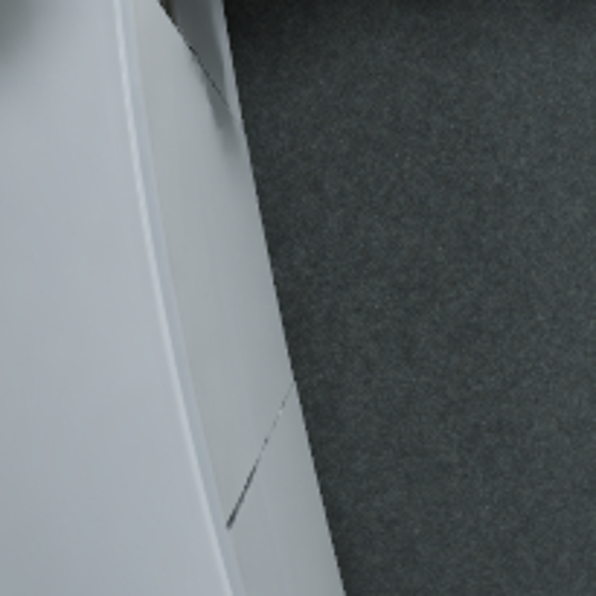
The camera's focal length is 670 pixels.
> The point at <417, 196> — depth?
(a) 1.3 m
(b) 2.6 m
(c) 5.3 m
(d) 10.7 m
(a)
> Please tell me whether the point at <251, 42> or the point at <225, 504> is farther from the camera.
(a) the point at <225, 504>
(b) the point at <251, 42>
(b)
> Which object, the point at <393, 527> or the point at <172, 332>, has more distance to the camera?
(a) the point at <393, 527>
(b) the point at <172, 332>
(a)
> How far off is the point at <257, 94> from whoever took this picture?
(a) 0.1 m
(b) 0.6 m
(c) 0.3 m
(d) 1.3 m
(d)
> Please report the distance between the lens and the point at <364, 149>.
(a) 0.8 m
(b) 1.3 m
(b)
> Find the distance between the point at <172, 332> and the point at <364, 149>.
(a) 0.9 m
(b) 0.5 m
(a)
